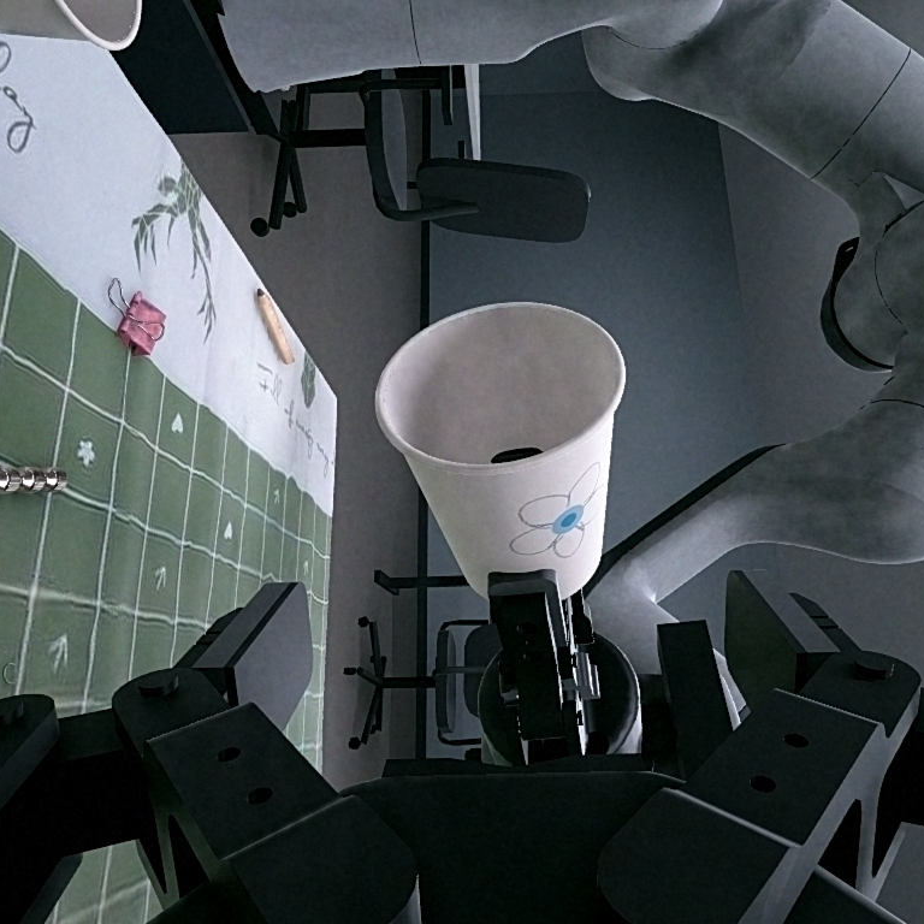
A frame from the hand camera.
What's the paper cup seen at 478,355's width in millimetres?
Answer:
65
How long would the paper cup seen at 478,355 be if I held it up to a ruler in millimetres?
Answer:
96
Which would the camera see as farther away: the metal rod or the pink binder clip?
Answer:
pink binder clip
